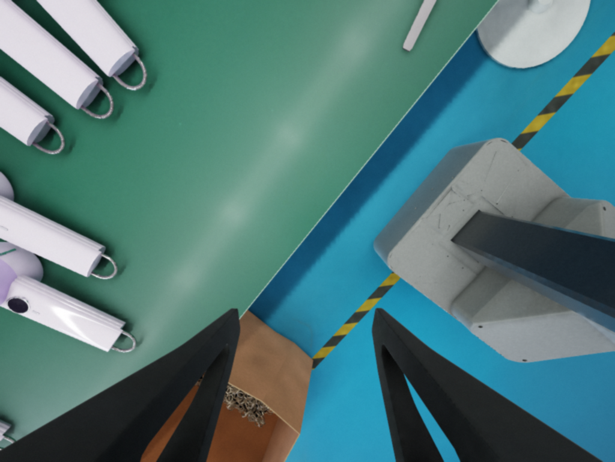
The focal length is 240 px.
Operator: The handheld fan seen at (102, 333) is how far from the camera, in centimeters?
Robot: Approximately 28.2 cm.
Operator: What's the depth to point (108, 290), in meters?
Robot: Its depth is about 0.297 m.
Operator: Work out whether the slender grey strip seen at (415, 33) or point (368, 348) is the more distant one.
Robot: It would be point (368, 348).
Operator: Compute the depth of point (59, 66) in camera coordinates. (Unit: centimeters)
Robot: It's roughly 21.8 cm from the lens.
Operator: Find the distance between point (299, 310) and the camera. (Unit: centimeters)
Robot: Close to 110.4 cm.
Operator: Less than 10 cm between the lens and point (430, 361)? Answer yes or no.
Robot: Yes
